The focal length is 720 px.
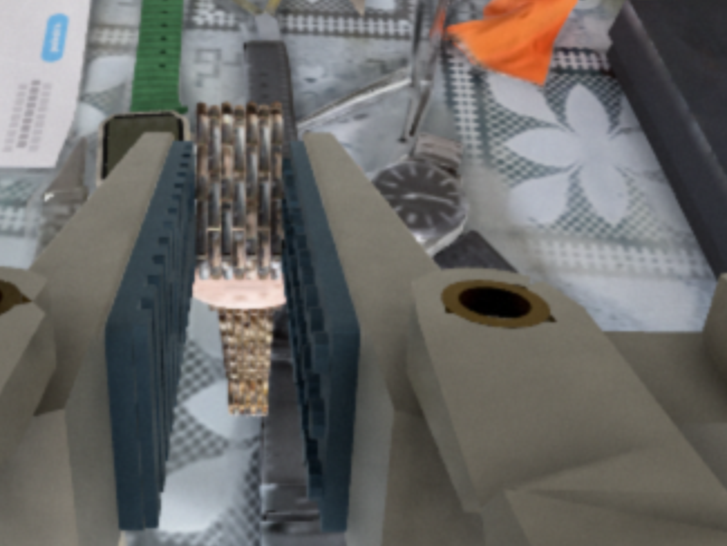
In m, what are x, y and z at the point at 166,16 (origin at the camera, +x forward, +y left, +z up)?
(0.374, 0.107, 0.139)

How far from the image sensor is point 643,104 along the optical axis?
1.232 feet

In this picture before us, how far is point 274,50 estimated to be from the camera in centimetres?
36.1

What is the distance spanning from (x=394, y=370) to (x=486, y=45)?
1.214ft

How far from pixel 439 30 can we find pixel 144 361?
1.200 feet

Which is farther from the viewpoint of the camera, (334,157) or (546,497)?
(334,157)

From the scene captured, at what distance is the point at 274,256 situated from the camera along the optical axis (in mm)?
101

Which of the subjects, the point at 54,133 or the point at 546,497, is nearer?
the point at 546,497

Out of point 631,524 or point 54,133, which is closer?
point 631,524

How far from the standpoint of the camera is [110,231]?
0.208 ft

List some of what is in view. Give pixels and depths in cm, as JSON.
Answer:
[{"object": "gold watch", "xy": [229, 233], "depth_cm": 9.9}, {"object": "white card", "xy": [5, 63], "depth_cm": 34.4}]

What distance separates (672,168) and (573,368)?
349mm

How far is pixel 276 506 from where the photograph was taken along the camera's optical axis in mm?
245

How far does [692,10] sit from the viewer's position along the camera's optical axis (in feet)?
1.23

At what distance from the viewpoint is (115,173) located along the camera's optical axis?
0.261ft

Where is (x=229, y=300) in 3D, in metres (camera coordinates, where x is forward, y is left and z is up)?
(0.165, 0.031, -0.006)

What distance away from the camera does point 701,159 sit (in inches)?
13.17

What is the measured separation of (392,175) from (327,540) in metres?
0.15
